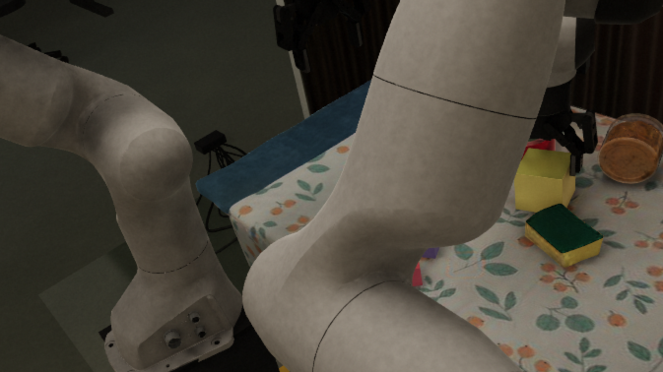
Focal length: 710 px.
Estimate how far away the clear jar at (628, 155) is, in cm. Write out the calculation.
Actual span ≈ 10.0 cm
Edge pixels: (620, 181), (642, 118)
Apparent span = √((642 − 620)² + (181 − 118)²) = 67 px
Depth = focal length × actual span / apparent span = 710 × 10.0 / 67 = 106.0 cm
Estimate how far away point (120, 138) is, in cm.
81.5
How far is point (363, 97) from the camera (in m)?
1.521
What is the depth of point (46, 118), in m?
0.800
